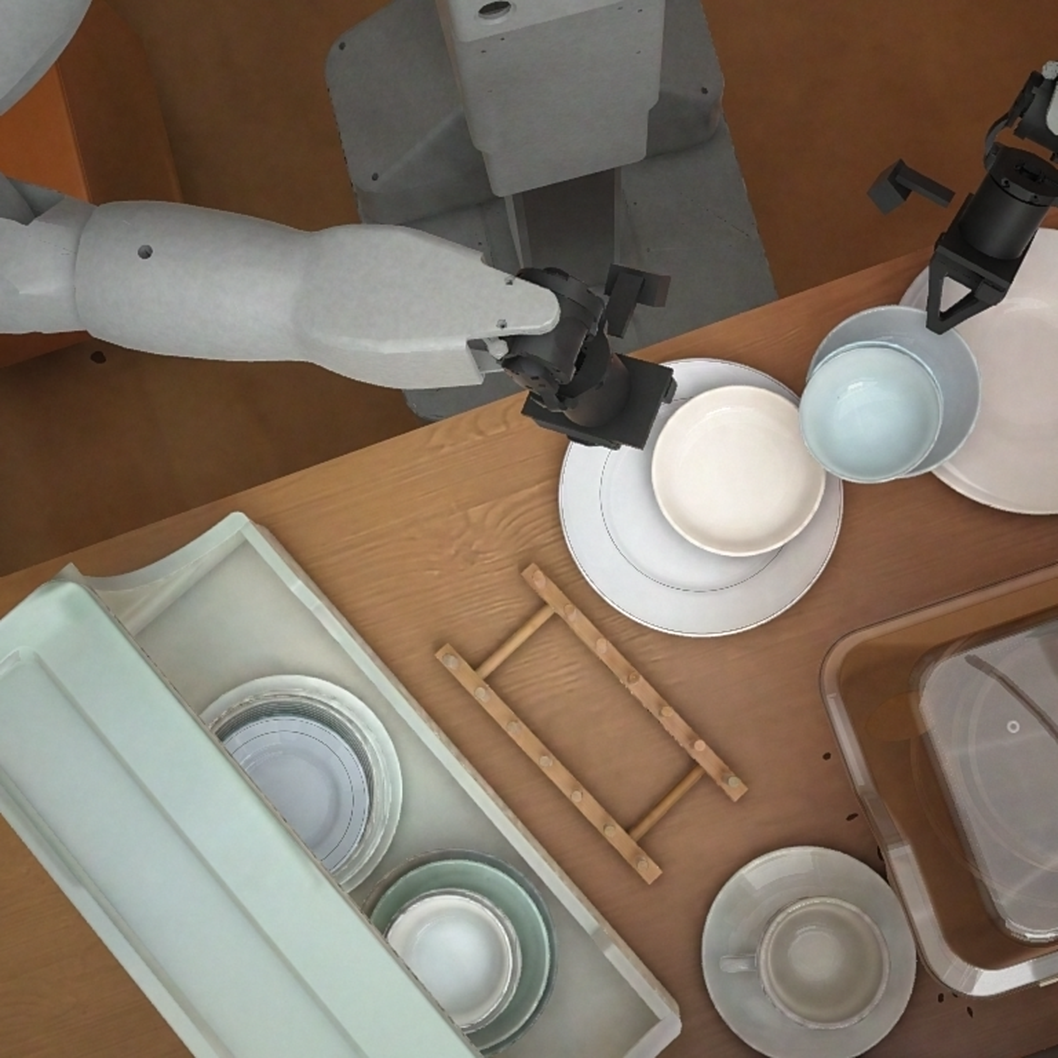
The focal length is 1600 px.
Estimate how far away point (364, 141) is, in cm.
199.9
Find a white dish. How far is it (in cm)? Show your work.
Location: (730, 441)
Edge pixels: (700, 394), (770, 550)
Apparent span = sqrt((770 - 700)^2 + (550 - 394)^2) = 171 px
True span ≈ 15.1 cm
Depth = focal length * true span / apparent span = 1600 * 15.1 / 171 = 141.3 cm
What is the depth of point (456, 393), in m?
2.063
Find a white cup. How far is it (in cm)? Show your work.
Location: (842, 967)
Edge pixels: (825, 895), (825, 1030)
Apparent span = 1030 - 895 = 135 px
True span ≈ 10.4 cm
Depth = focal length * true span / apparent span = 1600 * 10.4 / 135 = 123.3 cm
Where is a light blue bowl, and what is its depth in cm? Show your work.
Location: (887, 434)
Edge pixels: (799, 414), (941, 414)
Apparent span = 941 - 799 = 142 px
True span ≈ 11.6 cm
Depth = focal length * true span / apparent span = 1600 * 11.6 / 142 = 130.7 cm
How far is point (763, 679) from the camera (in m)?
1.408
